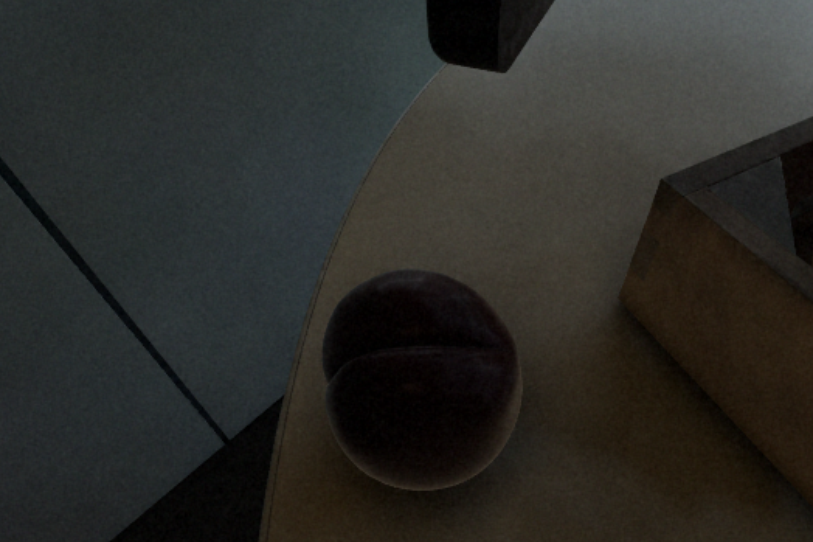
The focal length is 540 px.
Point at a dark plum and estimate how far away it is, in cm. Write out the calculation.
Pixel: (411, 368)
Edges: (415, 268), (429, 490)
Size in the image = √((429 − 415)² + (490 − 268)²) = 222 px
True size ≈ 5.3 cm
Depth = focal length × true size / size in the image = 540 × 5.3 / 222 = 12.9 cm
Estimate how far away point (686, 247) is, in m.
0.150
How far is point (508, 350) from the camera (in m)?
0.135
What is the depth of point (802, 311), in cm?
12.4
